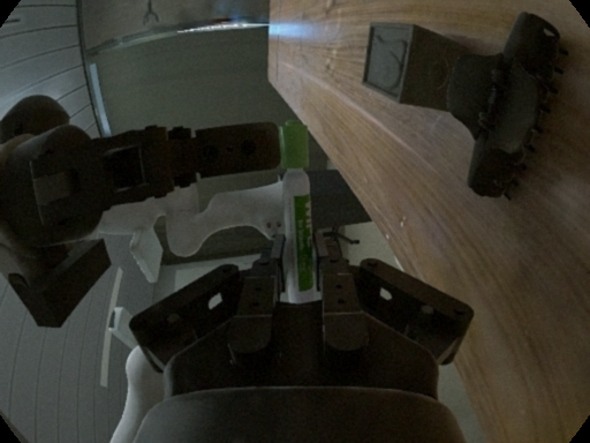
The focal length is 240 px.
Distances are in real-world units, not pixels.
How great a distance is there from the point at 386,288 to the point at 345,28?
1.104 feet

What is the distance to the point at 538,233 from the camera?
89 mm

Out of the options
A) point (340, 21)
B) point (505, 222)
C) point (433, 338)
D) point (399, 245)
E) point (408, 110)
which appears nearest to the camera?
point (433, 338)

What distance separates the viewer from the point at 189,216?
2.197ft

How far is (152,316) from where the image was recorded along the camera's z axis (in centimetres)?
7.6

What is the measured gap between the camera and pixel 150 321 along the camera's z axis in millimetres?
73

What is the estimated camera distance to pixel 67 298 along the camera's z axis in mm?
101

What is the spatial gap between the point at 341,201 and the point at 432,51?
63.5 centimetres

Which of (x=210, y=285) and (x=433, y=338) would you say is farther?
(x=210, y=285)

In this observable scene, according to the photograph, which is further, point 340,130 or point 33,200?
point 340,130

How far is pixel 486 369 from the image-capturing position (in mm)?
120

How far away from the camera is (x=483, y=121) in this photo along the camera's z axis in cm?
7.9

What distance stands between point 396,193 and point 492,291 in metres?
0.137

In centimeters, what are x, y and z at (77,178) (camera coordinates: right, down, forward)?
(-7.9, -1.6, 6.2)

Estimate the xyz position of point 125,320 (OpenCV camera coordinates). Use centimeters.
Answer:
(-36.7, 21.3, 40.5)

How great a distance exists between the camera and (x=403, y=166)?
214mm

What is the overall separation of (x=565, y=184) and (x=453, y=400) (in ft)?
5.453
